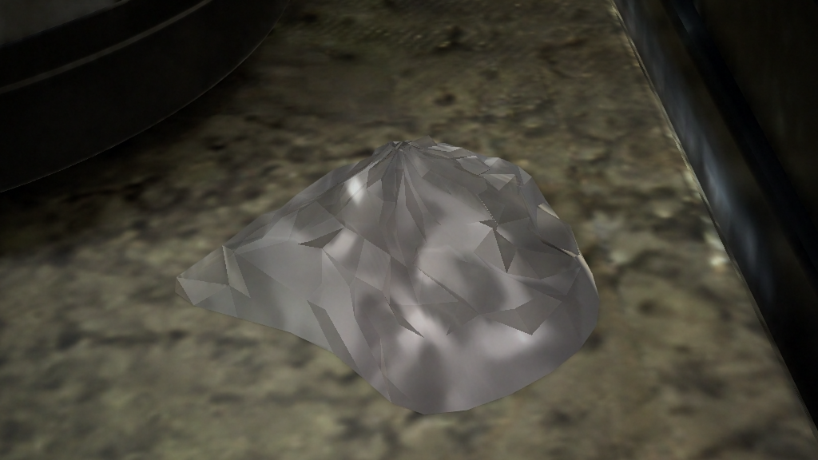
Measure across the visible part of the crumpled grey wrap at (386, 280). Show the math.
Real size ~ 5.2 cm
Opposite edges: (321, 177), (468, 409)
Size in pixels = sqrt((468 - 321)**2 + (409 - 177)**2) = 275 px
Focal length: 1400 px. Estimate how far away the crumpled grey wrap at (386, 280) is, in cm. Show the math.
Distance = focal length * real size / size in pixels = 1400 * 5.2 / 275 = 26.5 cm
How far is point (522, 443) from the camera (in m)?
0.232
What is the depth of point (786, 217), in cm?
25.2
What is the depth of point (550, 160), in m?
0.298
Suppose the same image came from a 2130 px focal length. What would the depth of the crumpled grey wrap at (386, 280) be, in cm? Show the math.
Distance = focal length * real size / size in pixels = 2130 * 5.2 / 275 = 40.3 cm
